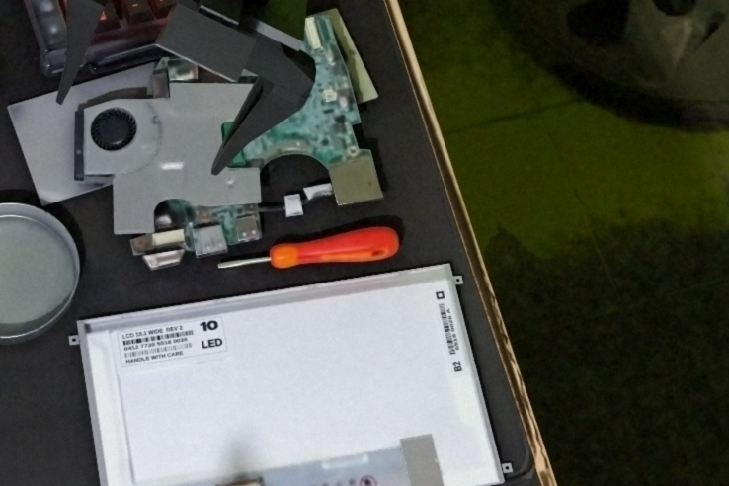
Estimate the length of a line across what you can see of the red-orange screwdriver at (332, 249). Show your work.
Actual span ≈ 11.4 cm
Edges: (218, 265), (399, 240)
Span in the image = √((399 − 218)² + (265 − 240)²) = 183 px
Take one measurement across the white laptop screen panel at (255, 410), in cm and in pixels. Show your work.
Actual span ≈ 23.6 cm
Edges: (92, 435), (478, 376)
Span in the image = √((478 − 92)² + (435 − 376)²) = 390 px
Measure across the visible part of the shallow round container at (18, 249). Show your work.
Actual span ≈ 9.3 cm
Edges: (6, 202), (6, 344)
Span in the image = 344 − 202 = 142 px
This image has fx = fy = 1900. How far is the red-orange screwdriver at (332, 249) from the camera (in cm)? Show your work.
Depth = focal length × actual span ÷ span in the image = 1900 × 11.4 ÷ 183 = 118.4 cm
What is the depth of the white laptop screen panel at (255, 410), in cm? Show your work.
Depth = focal length × actual span ÷ span in the image = 1900 × 23.6 ÷ 390 = 115.0 cm
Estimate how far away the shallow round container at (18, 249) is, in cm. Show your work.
Depth = focal length × actual span ÷ span in the image = 1900 × 9.3 ÷ 142 = 124.4 cm
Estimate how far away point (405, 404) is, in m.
1.157
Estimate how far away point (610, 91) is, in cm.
213.6
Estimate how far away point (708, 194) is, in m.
2.076
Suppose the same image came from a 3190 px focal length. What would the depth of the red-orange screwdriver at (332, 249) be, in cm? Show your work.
Depth = focal length × actual span ÷ span in the image = 3190 × 11.4 ÷ 183 = 198.7 cm
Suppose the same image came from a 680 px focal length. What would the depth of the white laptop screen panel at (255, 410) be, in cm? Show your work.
Depth = focal length × actual span ÷ span in the image = 680 × 23.6 ÷ 390 = 41.1 cm
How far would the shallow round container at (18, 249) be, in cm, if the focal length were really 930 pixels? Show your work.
Depth = focal length × actual span ÷ span in the image = 930 × 9.3 ÷ 142 = 60.9 cm
